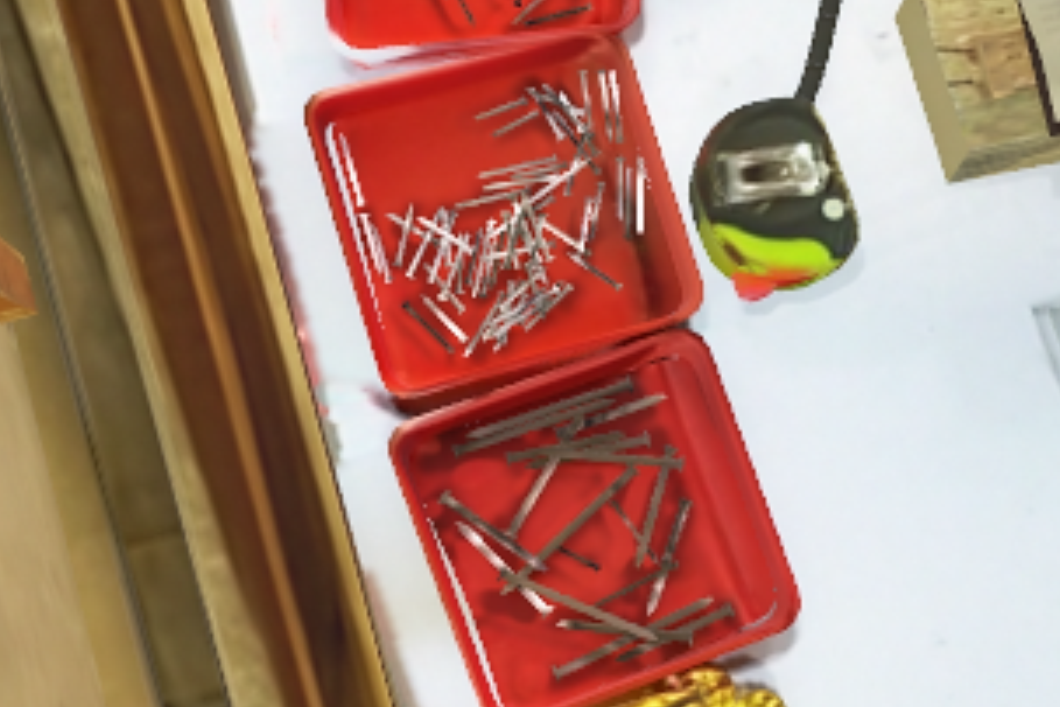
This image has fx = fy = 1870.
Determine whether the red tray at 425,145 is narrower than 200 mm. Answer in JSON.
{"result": true}
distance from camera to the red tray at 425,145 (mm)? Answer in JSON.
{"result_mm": 677}
